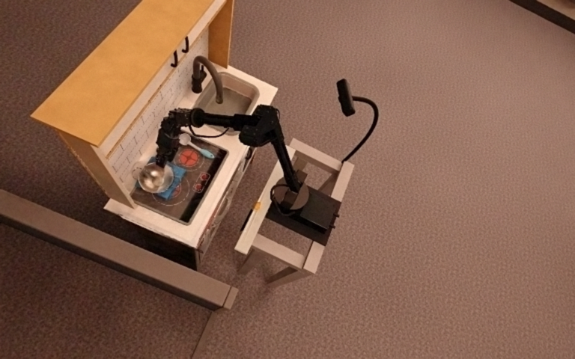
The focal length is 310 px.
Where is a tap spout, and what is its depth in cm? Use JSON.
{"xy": [205, 63], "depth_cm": 91.6}
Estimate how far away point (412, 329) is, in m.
1.597
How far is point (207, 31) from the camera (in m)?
1.032
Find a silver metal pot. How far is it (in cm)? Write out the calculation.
Pixel: (156, 177)
Endpoints: (151, 162), (161, 192)
Size in pixels = √((161 − 151)² + (192 − 162)²) = 32 px
True size ≈ 9.3 cm
Depth = focal length × true size / size in pixels = 310 × 9.3 / 32 = 90.1 cm
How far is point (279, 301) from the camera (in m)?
1.498
